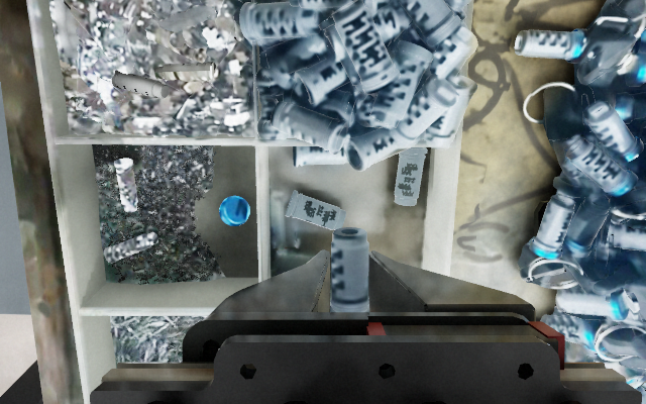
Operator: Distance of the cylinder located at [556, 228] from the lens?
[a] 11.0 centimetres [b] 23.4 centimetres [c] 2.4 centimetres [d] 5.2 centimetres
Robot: b
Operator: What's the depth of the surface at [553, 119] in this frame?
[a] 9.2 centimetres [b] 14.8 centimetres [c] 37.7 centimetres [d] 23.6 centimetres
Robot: d
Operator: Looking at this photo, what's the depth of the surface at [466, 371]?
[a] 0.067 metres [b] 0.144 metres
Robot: a
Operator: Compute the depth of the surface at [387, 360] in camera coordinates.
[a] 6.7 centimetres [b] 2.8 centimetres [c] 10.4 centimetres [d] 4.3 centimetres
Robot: a
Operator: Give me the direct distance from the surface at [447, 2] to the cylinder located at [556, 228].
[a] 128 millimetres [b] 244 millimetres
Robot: a
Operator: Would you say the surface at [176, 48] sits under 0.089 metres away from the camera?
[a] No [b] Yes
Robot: a
